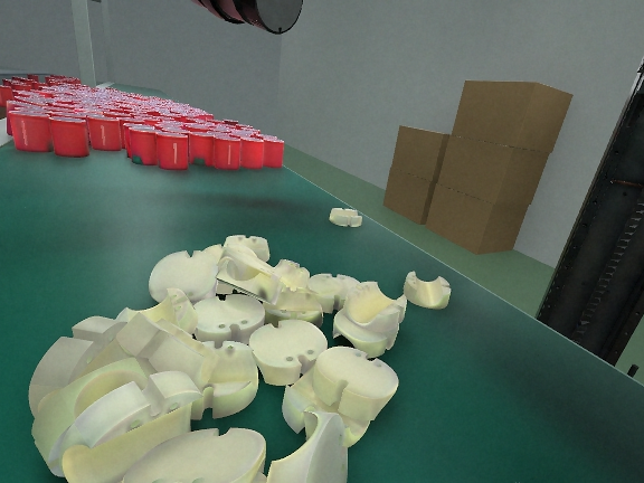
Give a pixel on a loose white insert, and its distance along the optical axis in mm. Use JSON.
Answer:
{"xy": [351, 376], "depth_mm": 107}

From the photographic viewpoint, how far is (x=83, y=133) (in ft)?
1.22

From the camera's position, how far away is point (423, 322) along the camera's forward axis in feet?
0.52

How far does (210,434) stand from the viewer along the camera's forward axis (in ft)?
0.29

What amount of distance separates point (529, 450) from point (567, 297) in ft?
2.08

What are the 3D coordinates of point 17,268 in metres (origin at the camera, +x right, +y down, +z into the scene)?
(-0.136, 0.012, 0.165)

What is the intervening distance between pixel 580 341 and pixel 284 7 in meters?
0.72

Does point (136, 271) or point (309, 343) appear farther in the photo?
point (136, 271)

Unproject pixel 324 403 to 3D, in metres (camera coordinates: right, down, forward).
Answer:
(0.002, 0.052, 0.108)

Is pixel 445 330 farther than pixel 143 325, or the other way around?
pixel 445 330

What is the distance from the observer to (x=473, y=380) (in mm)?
125

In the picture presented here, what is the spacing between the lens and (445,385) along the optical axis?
0.400 ft

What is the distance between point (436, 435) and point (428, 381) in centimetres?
2.3

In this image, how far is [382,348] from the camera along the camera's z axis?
0.432 feet

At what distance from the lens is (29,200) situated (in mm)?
244

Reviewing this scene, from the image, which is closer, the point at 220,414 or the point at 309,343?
the point at 220,414

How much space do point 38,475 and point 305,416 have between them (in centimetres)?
6.3

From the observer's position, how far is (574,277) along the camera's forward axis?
574mm
